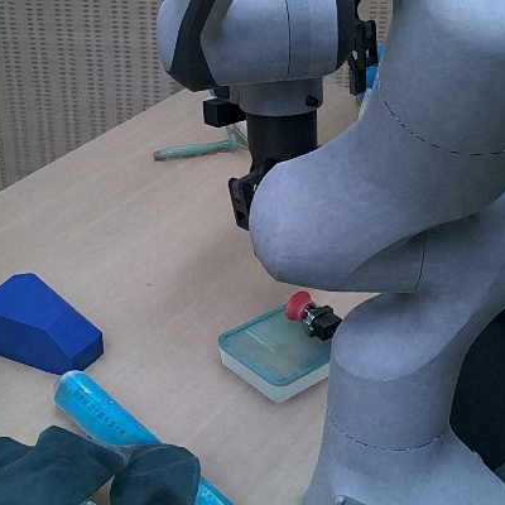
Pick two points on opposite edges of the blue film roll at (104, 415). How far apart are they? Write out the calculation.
Actual span ≈ 4.4 cm
Endpoints: (88, 435), (117, 402)
Span in pixels = √((117 - 88)² + (435 - 402)²) = 44 px
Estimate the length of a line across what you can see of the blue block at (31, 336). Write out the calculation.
Actual span ≈ 9.3 cm
Endpoints: (12, 360), (64, 300)
Span in pixels = √((64 - 12)² + (360 - 300)²) = 79 px
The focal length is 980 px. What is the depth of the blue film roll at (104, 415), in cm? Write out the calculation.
Depth = focal length · actual span / span in pixels = 980 · 4.4 / 44 = 98.0 cm
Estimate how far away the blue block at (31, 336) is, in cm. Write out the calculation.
Depth = focal length · actual span / span in pixels = 980 · 9.3 / 79 = 115.4 cm
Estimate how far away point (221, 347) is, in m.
1.131
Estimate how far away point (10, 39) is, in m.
2.151
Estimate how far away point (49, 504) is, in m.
0.819
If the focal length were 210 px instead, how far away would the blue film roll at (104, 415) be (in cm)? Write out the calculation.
Depth = focal length · actual span / span in pixels = 210 · 4.4 / 44 = 21.0 cm
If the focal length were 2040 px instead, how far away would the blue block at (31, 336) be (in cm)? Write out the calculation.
Depth = focal length · actual span / span in pixels = 2040 · 9.3 / 79 = 240.2 cm
